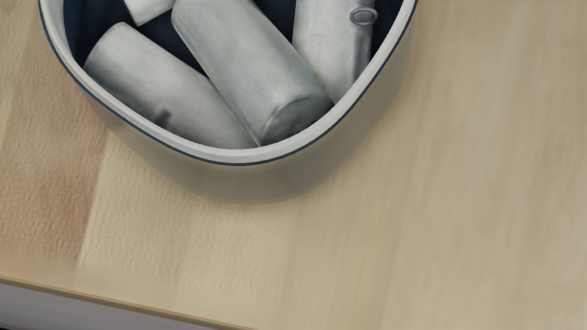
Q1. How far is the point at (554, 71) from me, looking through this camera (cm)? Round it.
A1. 84

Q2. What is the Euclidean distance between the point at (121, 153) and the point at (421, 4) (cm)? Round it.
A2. 14

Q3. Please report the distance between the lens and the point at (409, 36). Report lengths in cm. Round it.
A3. 77

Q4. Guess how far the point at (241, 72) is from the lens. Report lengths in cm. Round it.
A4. 79

